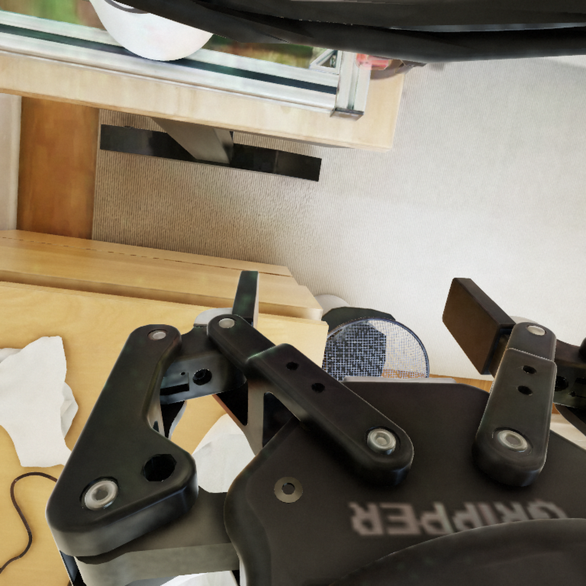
Q1. Say which is nearer to the lens: the black cord at 9,561 or the surface at 217,226.
A. the surface at 217,226
B. the black cord at 9,561
A1. B

Q2. Between the surface at 98,546 and the surface at 473,112, what's closest to the camera?
A. the surface at 473,112
B. the surface at 98,546
A2. B

Q3. which of the surface at 159,319 and the surface at 464,96 does the camera see from farther away
A. the surface at 464,96
B. the surface at 159,319
A3. A

Q4. What's the distance from my viewpoint to the surface at 6,179?
A. 2439 mm
B. 1121 mm
C. 515 mm
D. 237 mm
A4. B

